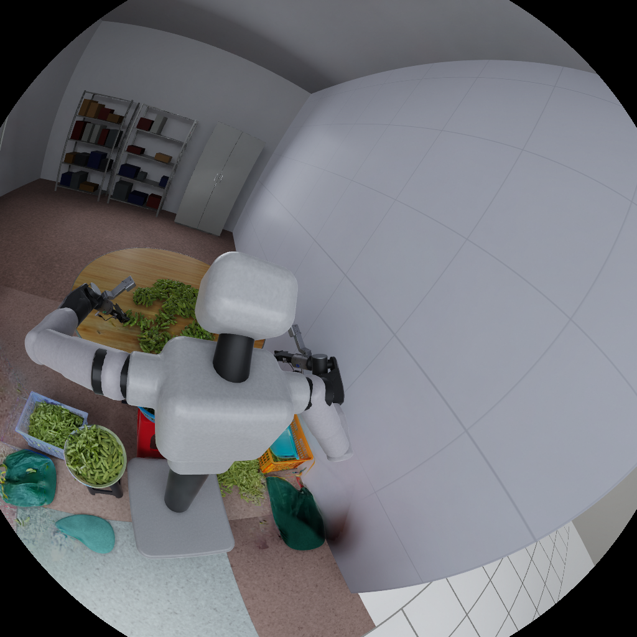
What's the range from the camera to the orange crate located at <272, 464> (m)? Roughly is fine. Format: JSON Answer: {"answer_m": 1.4}
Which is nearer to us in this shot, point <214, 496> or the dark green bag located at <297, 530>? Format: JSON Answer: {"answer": "point <214, 496>"}
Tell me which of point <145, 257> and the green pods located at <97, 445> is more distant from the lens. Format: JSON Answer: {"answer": "point <145, 257>"}
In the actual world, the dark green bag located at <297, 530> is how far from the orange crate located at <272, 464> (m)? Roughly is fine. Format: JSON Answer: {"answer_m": 0.5}
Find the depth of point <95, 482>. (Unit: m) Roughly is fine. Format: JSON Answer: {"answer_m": 0.6}
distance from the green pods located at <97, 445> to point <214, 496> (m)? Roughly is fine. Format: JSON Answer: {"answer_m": 0.6}
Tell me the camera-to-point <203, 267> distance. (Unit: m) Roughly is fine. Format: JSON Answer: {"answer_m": 1.7}
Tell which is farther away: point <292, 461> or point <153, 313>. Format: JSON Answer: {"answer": "point <292, 461>"}
